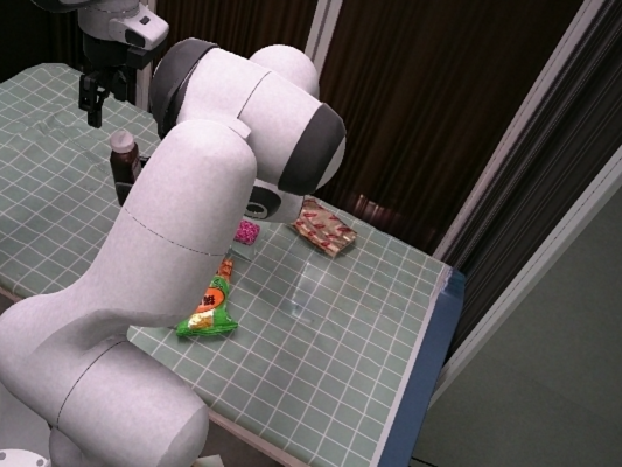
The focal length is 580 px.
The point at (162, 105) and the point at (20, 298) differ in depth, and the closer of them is the point at (162, 105).
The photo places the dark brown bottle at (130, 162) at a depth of 1040 millimeters.
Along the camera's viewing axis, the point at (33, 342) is 559 millimeters out.
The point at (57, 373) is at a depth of 555 millimeters.
